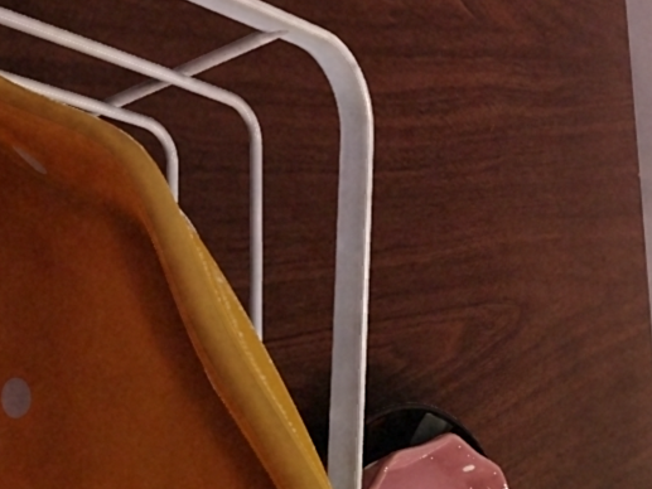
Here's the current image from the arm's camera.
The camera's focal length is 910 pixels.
Quick one: depth of the spot at [187, 182]? I need it in mm. Digits only.
353
Please report the distance between the lens and the spot at [429, 377]. I need it in mm. Digits only.
489
distance from camera to the spot at [593, 179]? I need it in mm. Digits only.
697
depth from camera for the spot at [419, 411]
I need it in mm. Digits only.
426
Compute the norm of the vector from the spot at [593, 179] to the spot at [419, 411]. I need it in mm. Digits only.
339
